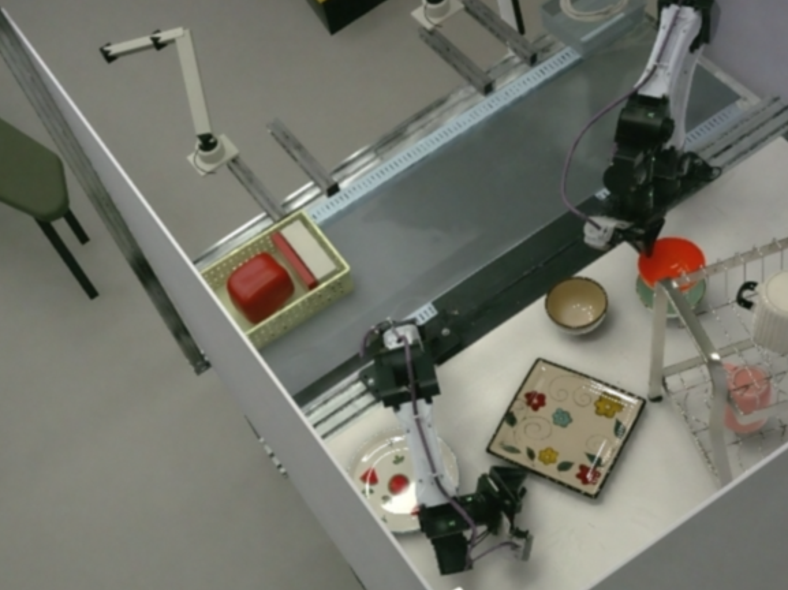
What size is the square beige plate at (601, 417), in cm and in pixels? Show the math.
True size ≈ 21.7 cm
Edge pixels: (512, 398), (621, 453)
Size in the image = √((621 - 512)² + (453 - 398)²) = 122 px
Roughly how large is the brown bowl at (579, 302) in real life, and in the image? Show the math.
True size ≈ 11.9 cm
Edge pixels: (554, 326), (598, 282)
Size in the image = √((598 - 554)² + (326 - 282)²) = 62 px
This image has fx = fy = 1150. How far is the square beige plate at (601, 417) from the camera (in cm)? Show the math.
Distance = focal length · true size / size in the image = 1150 · 21.7 / 122 = 204.5 cm
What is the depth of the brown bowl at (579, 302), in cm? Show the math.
Distance = focal length · true size / size in the image = 1150 · 11.9 / 62 = 220.7 cm
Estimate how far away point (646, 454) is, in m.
2.016
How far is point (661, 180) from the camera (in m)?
2.210
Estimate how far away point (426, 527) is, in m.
1.831
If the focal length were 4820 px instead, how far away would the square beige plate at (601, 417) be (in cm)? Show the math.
Distance = focal length · true size / size in the image = 4820 · 21.7 / 122 = 857.3 cm
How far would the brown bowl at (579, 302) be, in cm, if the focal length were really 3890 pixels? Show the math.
Distance = focal length · true size / size in the image = 3890 · 11.9 / 62 = 746.6 cm
